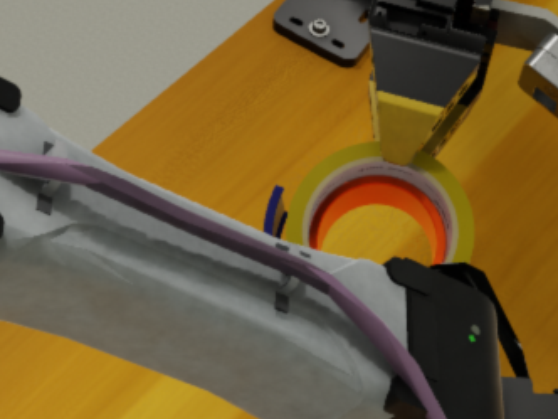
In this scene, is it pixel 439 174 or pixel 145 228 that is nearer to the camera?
pixel 145 228

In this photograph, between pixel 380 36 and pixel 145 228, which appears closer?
pixel 145 228

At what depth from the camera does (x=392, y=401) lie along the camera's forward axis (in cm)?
55.6

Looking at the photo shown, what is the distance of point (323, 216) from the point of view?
2.743 ft

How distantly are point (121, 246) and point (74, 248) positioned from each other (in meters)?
0.019

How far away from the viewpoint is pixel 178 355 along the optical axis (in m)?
0.545

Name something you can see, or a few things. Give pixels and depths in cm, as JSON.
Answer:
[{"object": "yellow tape roll", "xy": [439, 177], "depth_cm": 82.4}]

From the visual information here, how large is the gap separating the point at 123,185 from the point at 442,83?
339 millimetres

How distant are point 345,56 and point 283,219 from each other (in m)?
0.255

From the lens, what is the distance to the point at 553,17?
2.741ft

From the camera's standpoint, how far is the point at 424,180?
0.831 m

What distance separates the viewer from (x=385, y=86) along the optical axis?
0.810 meters

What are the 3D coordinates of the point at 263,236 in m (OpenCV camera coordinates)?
(-0.006, 0.010, 0.558)

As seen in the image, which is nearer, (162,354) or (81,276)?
(81,276)

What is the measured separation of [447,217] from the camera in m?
0.830

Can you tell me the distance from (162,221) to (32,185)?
0.149ft

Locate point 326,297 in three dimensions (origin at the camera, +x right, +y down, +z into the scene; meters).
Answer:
(0.017, 0.031, 0.559)

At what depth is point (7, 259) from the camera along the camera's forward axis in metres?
0.488
